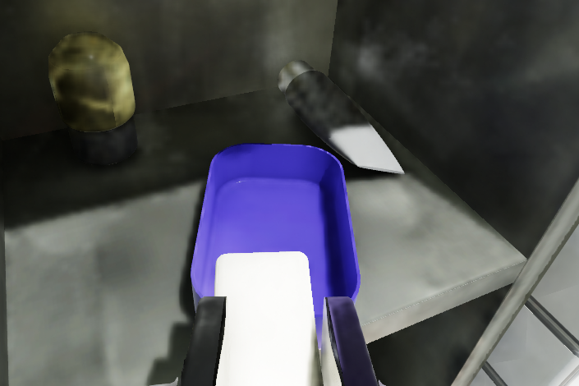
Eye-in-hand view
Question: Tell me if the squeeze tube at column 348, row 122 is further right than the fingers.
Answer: Yes.

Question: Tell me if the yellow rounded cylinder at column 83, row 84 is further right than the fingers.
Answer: No.

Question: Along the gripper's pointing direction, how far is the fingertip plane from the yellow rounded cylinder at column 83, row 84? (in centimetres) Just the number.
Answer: 14.2

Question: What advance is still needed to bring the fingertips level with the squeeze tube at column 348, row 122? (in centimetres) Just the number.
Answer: 17.6

